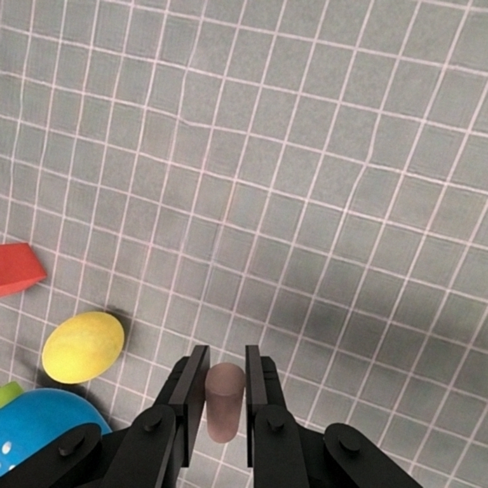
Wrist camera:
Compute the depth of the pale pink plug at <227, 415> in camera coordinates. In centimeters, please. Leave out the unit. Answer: 8.5
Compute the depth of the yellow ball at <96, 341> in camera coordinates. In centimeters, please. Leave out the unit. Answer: 18.6
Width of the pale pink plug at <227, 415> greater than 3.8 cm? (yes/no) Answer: No
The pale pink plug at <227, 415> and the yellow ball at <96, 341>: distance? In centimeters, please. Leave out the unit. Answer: 16.9
